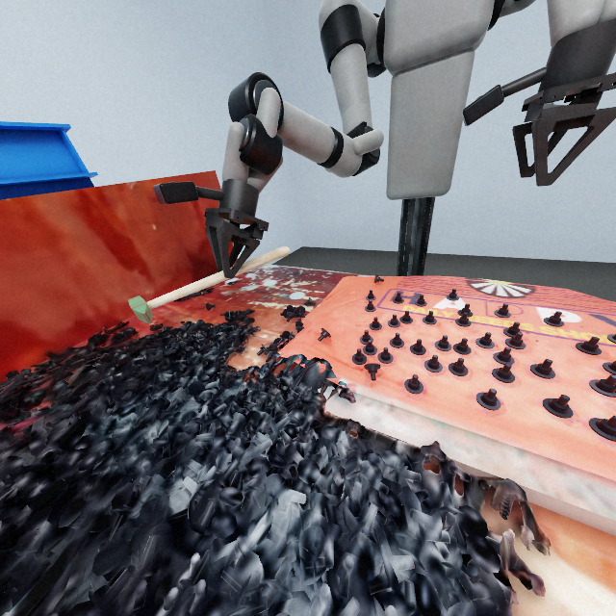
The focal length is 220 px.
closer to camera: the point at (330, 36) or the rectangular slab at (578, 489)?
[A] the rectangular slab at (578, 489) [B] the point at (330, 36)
A
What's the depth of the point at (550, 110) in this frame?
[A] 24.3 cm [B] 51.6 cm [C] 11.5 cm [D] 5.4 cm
A
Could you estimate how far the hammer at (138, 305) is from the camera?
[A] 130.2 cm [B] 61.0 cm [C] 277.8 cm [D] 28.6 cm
D
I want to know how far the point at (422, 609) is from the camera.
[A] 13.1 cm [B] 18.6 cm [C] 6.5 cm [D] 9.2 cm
D
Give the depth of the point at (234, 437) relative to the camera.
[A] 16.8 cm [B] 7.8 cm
A
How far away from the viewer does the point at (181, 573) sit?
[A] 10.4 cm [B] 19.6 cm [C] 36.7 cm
A
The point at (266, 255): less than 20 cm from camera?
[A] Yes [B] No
B
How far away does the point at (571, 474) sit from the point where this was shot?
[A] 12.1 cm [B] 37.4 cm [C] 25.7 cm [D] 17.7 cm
A
